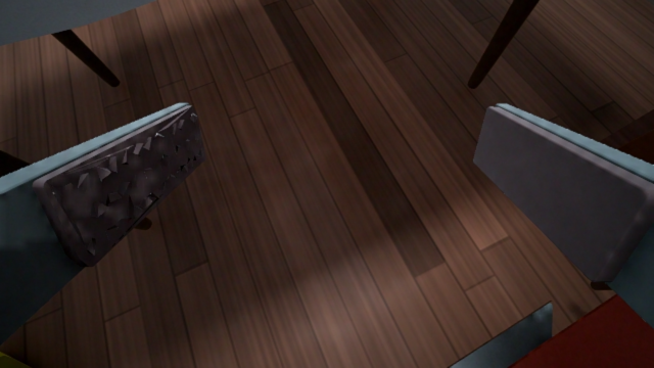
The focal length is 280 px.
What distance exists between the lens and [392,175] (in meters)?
0.872

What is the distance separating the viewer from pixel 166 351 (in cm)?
71.4

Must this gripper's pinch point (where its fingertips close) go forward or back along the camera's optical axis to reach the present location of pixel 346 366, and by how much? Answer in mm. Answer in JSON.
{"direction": "forward", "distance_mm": 591}

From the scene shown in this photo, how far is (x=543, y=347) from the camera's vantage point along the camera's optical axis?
1.497 ft

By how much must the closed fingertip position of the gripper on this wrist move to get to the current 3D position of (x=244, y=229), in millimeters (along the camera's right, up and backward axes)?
(-246, -151, -730)

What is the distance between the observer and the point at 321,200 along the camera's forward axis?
0.849m

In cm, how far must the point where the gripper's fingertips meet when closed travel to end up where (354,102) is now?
92.8

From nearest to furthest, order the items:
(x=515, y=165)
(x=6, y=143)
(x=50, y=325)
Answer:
(x=515, y=165), (x=50, y=325), (x=6, y=143)

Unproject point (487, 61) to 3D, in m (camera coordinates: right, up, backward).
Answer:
(0.499, 0.378, -0.867)

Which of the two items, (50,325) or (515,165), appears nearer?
(515,165)

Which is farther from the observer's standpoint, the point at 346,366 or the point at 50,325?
the point at 50,325

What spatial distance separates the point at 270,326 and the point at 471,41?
3.930 feet

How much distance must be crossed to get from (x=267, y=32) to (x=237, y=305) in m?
1.007

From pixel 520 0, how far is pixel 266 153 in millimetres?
799

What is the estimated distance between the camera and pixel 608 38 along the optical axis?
104.5cm

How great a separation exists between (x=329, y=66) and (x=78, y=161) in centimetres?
108.3

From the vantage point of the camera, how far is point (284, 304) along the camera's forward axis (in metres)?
0.745

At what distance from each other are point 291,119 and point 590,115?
0.992m

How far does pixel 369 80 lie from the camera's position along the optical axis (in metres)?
1.014

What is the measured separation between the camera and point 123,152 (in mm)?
63

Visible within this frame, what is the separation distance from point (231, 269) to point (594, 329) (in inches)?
30.67

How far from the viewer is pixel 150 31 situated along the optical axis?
45.37 inches

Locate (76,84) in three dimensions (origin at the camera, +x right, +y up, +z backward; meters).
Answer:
(-0.951, 0.378, -1.060)

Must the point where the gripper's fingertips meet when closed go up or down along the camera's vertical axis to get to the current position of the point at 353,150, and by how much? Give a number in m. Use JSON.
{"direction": "up", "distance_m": 0.091}

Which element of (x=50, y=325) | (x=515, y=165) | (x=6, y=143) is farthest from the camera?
(x=6, y=143)

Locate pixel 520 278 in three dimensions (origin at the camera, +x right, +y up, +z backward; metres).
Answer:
(0.517, -0.252, -0.747)

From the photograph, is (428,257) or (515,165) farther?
(428,257)
